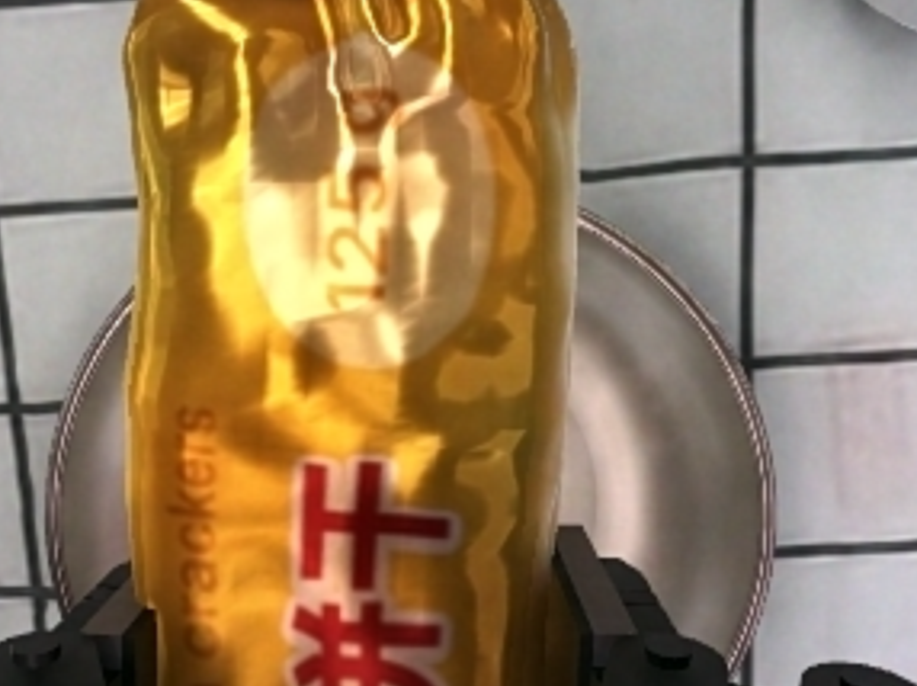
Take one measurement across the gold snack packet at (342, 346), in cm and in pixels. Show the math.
True size ≈ 4.8 cm
Edges: (128, 346), (569, 346)
Size in the image = 569 - 128 = 441 px
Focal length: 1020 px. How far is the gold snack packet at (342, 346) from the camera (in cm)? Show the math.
Depth = focal length × true size / size in the image = 1020 × 4.8 / 441 = 11.1 cm
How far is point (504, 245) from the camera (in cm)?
10.5
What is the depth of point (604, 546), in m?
0.20
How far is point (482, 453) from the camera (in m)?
0.11
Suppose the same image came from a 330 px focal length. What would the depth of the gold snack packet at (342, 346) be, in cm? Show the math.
Depth = focal length × true size / size in the image = 330 × 4.8 / 441 = 3.6 cm
